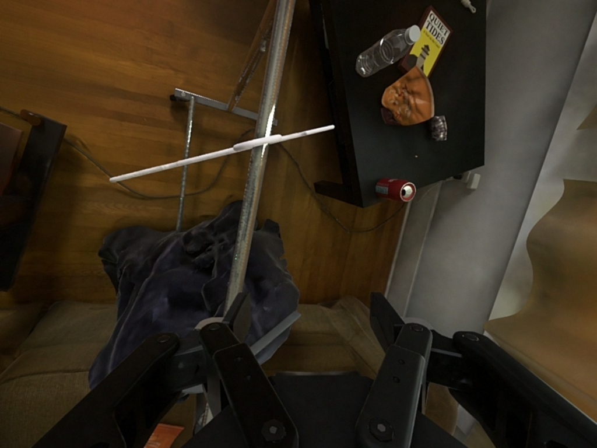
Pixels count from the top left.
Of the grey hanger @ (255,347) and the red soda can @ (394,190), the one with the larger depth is the red soda can.
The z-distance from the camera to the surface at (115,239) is 0.911 metres.
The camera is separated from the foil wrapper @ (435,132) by 0.795 metres.
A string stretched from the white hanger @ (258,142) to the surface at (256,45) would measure 0.218 metres.
